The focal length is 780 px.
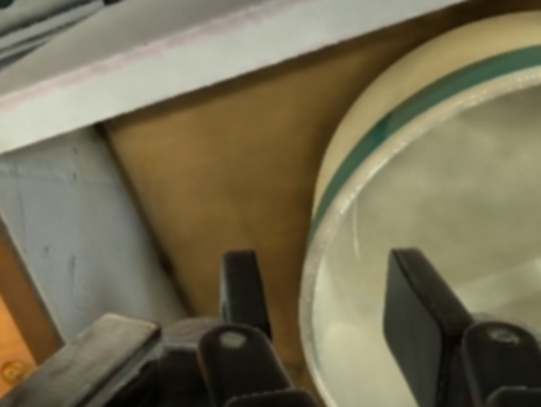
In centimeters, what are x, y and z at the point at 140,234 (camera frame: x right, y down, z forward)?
(-4.2, 1.0, 24.6)

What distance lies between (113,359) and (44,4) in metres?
0.67

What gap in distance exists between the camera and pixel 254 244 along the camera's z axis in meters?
0.25

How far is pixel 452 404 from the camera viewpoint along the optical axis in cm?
13.9

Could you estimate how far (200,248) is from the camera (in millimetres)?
252

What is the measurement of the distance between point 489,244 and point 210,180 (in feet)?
0.29

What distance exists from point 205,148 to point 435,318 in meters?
0.11

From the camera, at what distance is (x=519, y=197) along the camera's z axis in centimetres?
23.5

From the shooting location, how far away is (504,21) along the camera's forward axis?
200 mm

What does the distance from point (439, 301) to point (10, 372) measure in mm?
96

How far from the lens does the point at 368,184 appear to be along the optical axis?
23.5 centimetres

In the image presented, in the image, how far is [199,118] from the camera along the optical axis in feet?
0.76

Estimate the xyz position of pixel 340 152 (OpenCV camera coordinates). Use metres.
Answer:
(0.018, -0.013, 0.201)

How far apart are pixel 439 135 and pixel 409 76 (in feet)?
0.12

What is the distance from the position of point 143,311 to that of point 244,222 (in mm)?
42

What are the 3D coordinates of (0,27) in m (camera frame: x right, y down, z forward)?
(-0.261, -0.170, 0.733)

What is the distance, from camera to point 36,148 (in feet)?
0.64

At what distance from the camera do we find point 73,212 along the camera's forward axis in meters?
0.21
